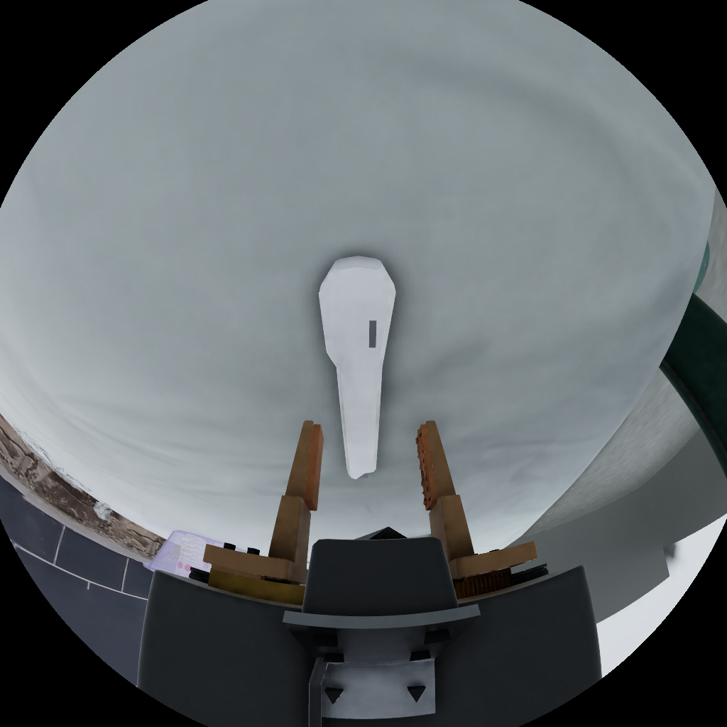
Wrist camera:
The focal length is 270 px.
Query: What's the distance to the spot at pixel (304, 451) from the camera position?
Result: 4.0 in
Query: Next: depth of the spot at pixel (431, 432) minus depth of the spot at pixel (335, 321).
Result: 0.9 in
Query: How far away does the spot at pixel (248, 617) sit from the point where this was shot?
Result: 1.7 in
